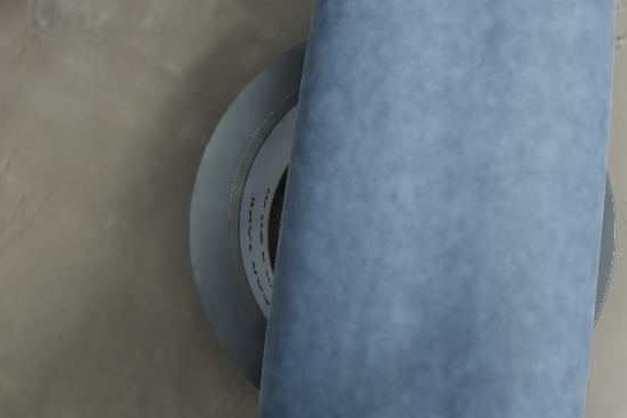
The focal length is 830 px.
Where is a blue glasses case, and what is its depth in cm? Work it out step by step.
Location: (395, 403)
Edge pixels: (283, 200), (601, 232)
Size in the image = √((601 - 283)² + (232 - 200)²) = 320 px
True size ≈ 6.2 cm
Distance from the camera = focal length × true size / size in the image = 830 × 6.2 / 320 = 16.1 cm
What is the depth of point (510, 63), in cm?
15.7
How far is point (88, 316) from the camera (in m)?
0.235
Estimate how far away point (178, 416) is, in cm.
23.0
